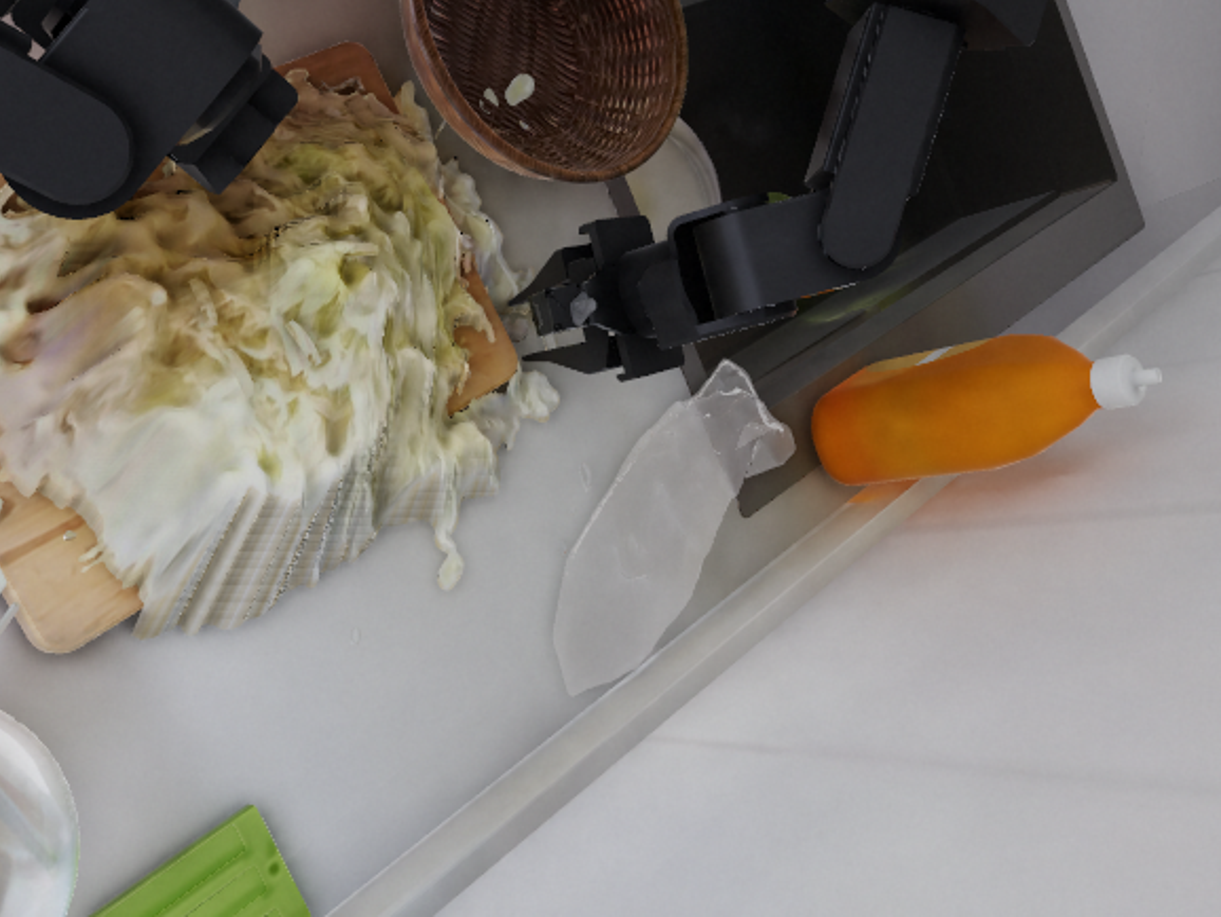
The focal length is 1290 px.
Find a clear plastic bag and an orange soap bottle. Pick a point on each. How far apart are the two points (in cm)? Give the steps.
Clear plastic bag: pixel (639, 539), depth ≈ 92.8 cm
Orange soap bottle: pixel (1044, 387), depth ≈ 91.8 cm
Difference in the image plane ≈ 30.7 cm
Depth difference = 92.8 - 91.8 = 1.0 cm
Straight-line distance = sqrt(difference in the image plane^2 + depth difference^2) = sqrt(30.7^2 + 1.0^2) = 30.7 cm
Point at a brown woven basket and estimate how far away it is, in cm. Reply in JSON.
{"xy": [588, 129], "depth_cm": 93.7}
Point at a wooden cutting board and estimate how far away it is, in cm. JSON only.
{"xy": [53, 584], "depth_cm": 67.1}
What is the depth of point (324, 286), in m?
0.679
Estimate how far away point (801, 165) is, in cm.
140.1
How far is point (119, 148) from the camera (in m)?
0.490
